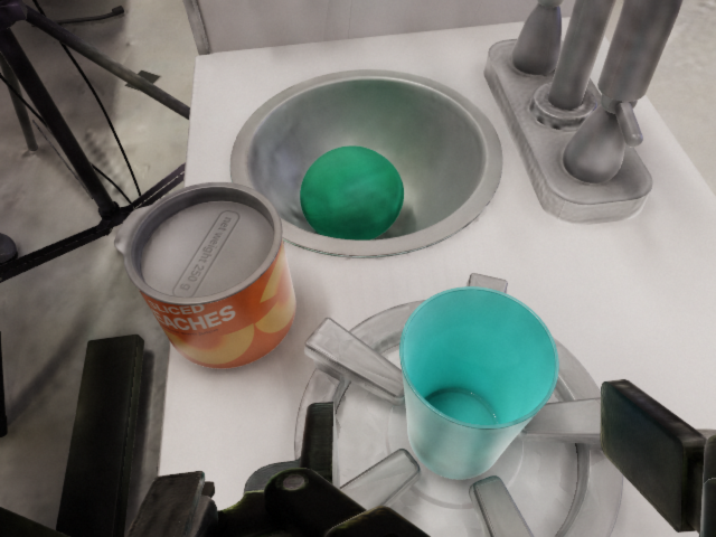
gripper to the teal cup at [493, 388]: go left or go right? right
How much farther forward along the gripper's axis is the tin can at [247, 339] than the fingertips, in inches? 3 in
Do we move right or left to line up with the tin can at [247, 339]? left
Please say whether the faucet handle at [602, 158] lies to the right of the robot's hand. yes
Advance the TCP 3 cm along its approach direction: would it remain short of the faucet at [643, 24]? yes
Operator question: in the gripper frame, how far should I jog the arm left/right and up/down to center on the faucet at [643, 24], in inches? right: 3 in, up: 5 in
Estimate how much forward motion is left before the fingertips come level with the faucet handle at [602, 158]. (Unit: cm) 14 cm
